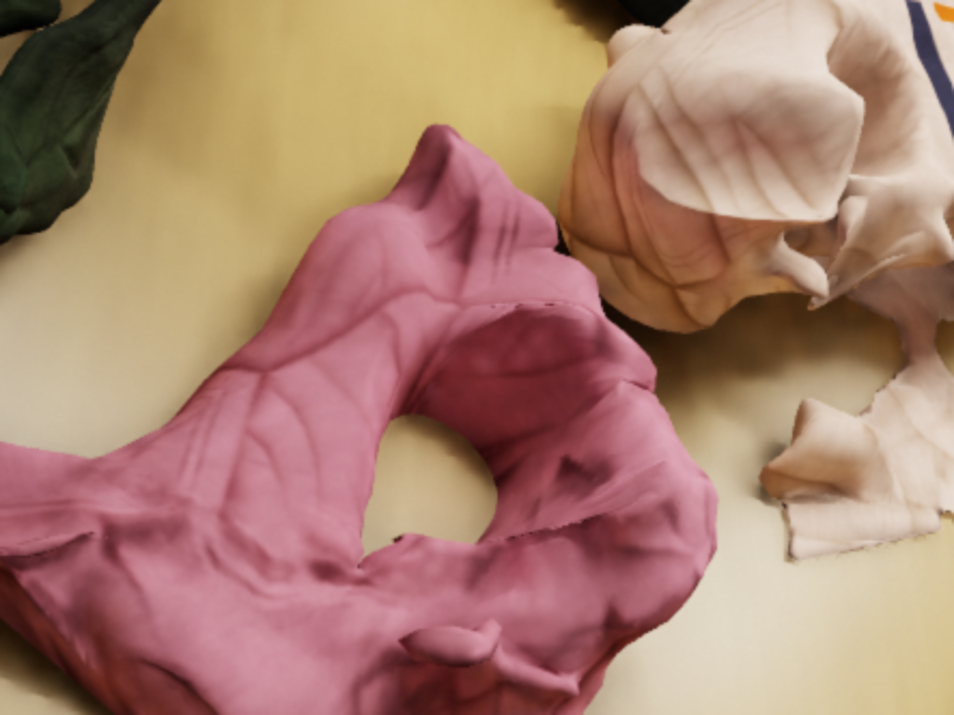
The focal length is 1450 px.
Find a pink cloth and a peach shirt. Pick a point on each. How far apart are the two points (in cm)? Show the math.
Pink cloth: pixel (138, 576), depth ~ 31.3 cm
Peach shirt: pixel (823, 134), depth ~ 38.4 cm
Difference across the image ~ 19.7 cm
Depth difference = 38.4 - 31.3 = 7.1 cm
Distance = sqrt(difference across the image**2 + depth difference**2) = sqrt(19.7**2 + 7.1**2) = 20.9 cm
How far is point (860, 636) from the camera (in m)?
0.43
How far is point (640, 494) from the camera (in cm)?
33.2
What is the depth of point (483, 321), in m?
0.38
